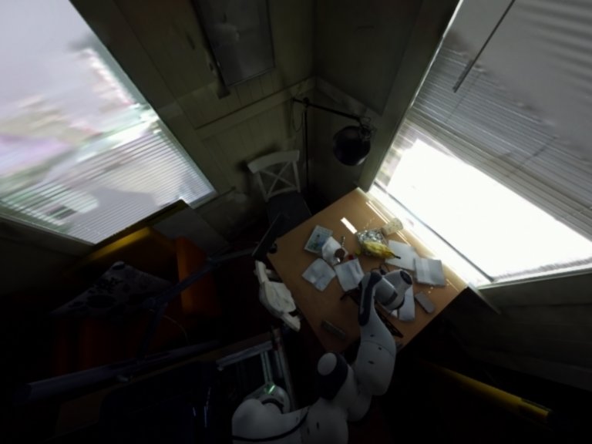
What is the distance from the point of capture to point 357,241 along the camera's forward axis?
4.038 feet

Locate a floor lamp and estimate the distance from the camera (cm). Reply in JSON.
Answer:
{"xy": [354, 142], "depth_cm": 86.1}

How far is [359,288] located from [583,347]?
3.097 feet

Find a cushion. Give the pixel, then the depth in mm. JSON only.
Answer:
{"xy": [95, 302], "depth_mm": 1199}

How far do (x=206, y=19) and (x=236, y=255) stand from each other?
1.015 meters

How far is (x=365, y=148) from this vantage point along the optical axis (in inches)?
34.97

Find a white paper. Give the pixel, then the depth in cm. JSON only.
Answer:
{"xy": [316, 271], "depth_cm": 114.2}

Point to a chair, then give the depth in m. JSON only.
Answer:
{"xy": [287, 204], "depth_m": 1.717}

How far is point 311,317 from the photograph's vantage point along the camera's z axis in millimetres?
1041

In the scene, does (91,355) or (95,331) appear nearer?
(91,355)

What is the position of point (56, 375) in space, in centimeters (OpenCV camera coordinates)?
(-138.4, 88.5, 104.7)

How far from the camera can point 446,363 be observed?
4.833ft

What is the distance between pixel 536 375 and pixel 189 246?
2.423m

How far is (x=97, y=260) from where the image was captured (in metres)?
1.177

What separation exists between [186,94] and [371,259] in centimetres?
140.2

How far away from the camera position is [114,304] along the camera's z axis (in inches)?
49.56

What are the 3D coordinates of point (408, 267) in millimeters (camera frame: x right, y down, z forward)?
(692, 281, 1110)

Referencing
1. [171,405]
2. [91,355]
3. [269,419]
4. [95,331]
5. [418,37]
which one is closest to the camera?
[269,419]

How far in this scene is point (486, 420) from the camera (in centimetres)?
131.1

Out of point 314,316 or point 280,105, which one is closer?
point 314,316

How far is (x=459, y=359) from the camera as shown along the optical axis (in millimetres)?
1479
